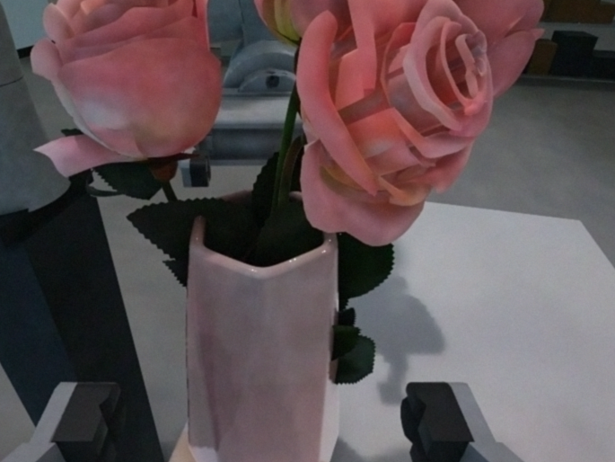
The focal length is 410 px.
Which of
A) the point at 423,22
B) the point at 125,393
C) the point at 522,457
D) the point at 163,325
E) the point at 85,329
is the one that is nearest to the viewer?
the point at 423,22

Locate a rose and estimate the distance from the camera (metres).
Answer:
(409, 79), 0.093 metres

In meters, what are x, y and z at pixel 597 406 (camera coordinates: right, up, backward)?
(0.223, -0.136, -0.345)

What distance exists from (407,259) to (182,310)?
42.90 inches

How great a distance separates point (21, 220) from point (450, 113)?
49.9 cm

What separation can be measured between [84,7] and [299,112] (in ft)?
0.269

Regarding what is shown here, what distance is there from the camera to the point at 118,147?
0.460ft

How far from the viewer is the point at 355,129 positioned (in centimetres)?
11.2

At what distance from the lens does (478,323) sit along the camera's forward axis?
409 mm

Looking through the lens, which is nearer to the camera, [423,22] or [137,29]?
[423,22]

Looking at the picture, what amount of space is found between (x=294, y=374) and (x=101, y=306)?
1.787 feet

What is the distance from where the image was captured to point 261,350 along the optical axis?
162mm

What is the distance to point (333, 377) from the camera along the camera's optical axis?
212mm

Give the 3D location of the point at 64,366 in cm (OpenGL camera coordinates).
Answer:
(-35.6, -19.8, -56.4)

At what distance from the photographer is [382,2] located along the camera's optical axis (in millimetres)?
104

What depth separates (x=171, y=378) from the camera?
3.833ft

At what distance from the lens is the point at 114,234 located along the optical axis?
1.727 meters

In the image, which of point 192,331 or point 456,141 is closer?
point 456,141
